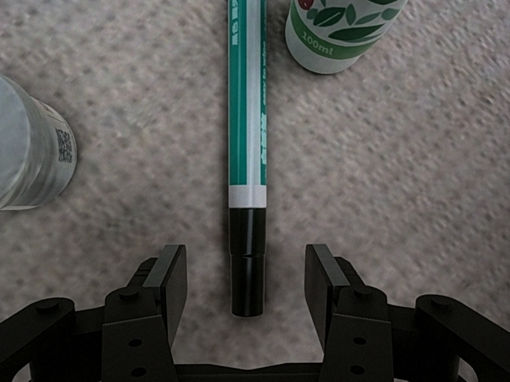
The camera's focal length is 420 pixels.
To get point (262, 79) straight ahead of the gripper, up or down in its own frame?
Up.

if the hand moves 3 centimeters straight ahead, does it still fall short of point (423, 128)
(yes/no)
Yes.

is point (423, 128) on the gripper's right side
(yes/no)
Yes.

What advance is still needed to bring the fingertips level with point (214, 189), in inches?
1.5 inches.

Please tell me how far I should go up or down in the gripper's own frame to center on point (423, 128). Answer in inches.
1.9 inches up.

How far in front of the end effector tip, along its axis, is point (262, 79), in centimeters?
3.8 centimeters.

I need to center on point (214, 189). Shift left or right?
Left.

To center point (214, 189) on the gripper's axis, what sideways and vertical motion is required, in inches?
0.5 inches left, 0.9 inches up.

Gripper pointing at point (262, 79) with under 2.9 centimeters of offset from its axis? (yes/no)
No.

